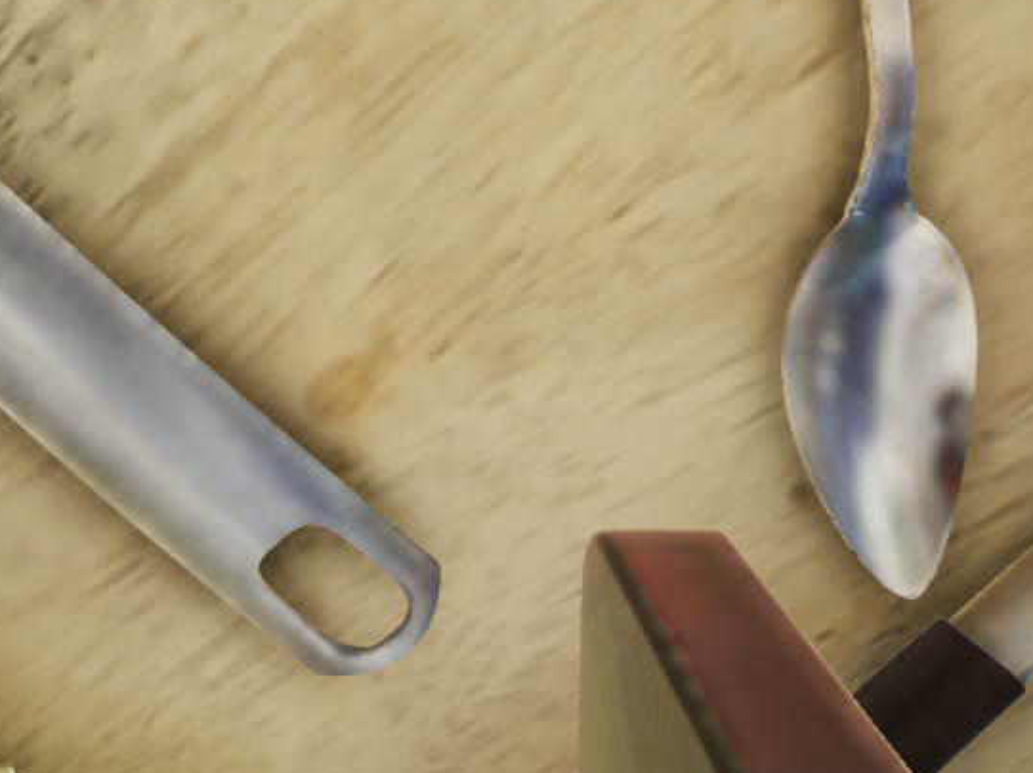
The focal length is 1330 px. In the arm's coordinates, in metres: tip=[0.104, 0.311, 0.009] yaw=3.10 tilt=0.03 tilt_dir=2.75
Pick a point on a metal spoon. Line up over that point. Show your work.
Metal spoon: pixel (875, 474)
Spot straight below the gripper: (265, 310)
Error right in the picture ~ 0.082 m
Error up in the picture ~ -0.022 m
Picture right, in the arm's axes = (cos(yaw), sin(yaw)) = (cos(3.10), sin(3.10)) = (-0.999, 0.042)
Picture up, in the arm's axes = (-sin(yaw), cos(yaw)) = (-0.042, -0.999)
Move = error right * picture right + error up * picture up = 0.082 * (-0.999, 0.042) + (-0.022) * (-0.042, -0.999) = (-0.081, 0.025) m
New position = tip + move = (0.104, 0.311) + (-0.081, 0.025) = (0.023, 0.336) m
Length of the move = sqrt((-0.081)**2 + 0.025**2) = 0.085 m
Lined up before moving (within 0.02 m)? 0.085 >= 0.02, so no
